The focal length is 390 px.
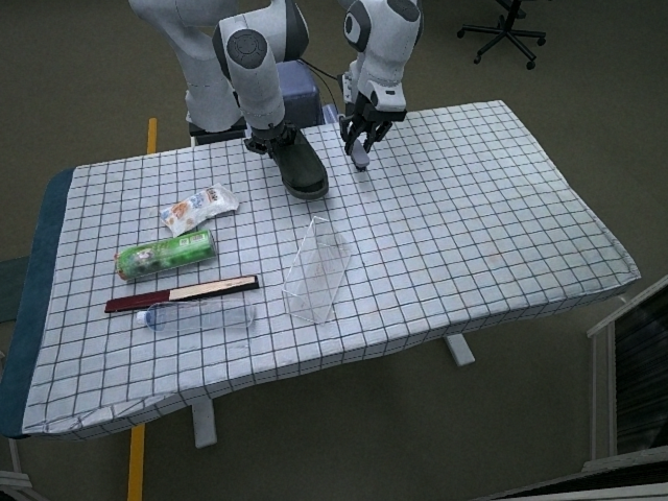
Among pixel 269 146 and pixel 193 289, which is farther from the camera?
pixel 269 146

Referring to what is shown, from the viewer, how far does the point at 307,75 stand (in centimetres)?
130.4

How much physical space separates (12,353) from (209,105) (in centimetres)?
76.1

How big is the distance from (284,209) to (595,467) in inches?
50.81

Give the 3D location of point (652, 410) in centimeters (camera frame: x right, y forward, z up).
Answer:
(91.2, 110.4, -45.8)

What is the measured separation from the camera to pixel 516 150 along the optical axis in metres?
1.15

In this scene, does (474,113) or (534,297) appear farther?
(474,113)

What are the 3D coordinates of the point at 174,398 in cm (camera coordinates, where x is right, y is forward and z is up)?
(-31.1, 75.5, -28.9)

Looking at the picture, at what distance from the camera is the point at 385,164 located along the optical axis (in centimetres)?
110.7

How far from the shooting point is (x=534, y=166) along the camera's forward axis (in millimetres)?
1108

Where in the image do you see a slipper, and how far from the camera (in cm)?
(293,163), 92.2 cm

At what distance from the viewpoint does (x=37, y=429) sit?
70.5 centimetres

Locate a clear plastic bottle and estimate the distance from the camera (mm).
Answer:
(164, 317), 771 mm

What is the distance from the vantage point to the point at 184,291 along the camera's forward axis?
2.780 ft

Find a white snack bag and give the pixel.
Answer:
(206, 201)

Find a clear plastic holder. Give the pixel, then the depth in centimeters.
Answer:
(321,265), 81.0 centimeters

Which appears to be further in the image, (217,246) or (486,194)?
(486,194)

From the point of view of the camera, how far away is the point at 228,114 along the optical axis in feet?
3.77

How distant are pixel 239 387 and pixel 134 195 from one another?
0.59m

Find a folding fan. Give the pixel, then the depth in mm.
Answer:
[189,289], 849 mm

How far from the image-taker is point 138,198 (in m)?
1.02

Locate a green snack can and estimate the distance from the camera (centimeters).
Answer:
[183, 253], 85.8 centimeters

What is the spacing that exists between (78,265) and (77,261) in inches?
0.53
